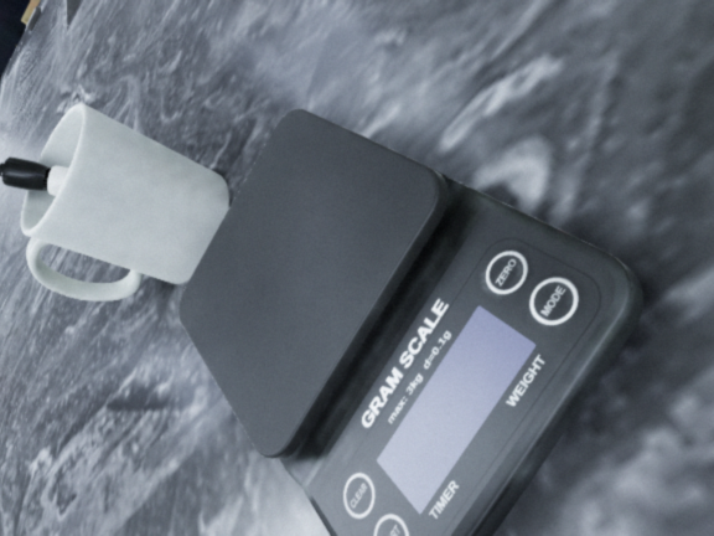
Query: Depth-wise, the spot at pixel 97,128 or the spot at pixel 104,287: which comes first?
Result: Between the spot at pixel 97,128 and the spot at pixel 104,287, the one closer to the camera is the spot at pixel 97,128.
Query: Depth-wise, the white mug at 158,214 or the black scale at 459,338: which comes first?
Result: Between the white mug at 158,214 and the black scale at 459,338, the one closer to the camera is the black scale.
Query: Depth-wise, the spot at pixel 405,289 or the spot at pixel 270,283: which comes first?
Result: Between the spot at pixel 405,289 and the spot at pixel 270,283, the one closer to the camera is the spot at pixel 405,289.
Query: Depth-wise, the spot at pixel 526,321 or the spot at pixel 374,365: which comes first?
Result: Between the spot at pixel 526,321 and the spot at pixel 374,365, the one closer to the camera is the spot at pixel 526,321.
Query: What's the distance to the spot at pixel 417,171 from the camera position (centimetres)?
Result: The z-distance from the camera to the spot at pixel 417,171 is 20.3 cm.
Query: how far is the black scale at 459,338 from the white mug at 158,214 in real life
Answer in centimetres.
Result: The real-world distance between the white mug at 158,214 and the black scale at 459,338 is approximately 20.2 cm.
